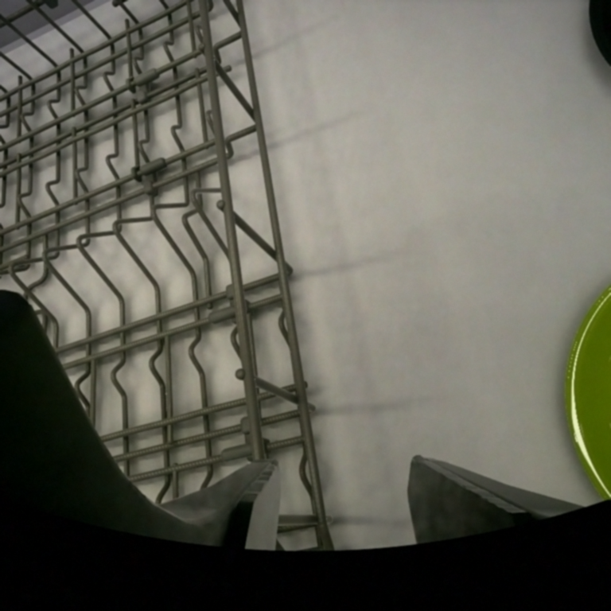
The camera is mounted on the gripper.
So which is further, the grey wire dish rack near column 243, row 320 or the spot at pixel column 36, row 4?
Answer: spot at pixel column 36, row 4
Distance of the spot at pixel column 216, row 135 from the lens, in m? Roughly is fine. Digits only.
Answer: 0.28
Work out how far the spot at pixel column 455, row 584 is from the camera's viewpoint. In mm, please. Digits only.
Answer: 18
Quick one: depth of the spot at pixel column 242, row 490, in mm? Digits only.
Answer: 89
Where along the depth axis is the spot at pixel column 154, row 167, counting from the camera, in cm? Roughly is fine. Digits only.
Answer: 41
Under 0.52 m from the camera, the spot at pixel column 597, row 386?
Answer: yep
